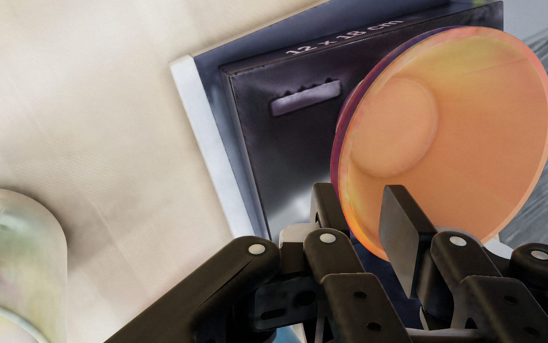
the spot at (546, 25) camera depth: 1654 mm
the spot at (240, 134) camera distance: 267 mm
range to the spot at (503, 83): 244 mm
the spot at (147, 250) depth (from camera): 315 mm
spatial distance the spot at (503, 83) to the spot at (240, 134): 141 mm
deeper object, the spot at (400, 62) vs the spot at (187, 189): the spot at (187, 189)
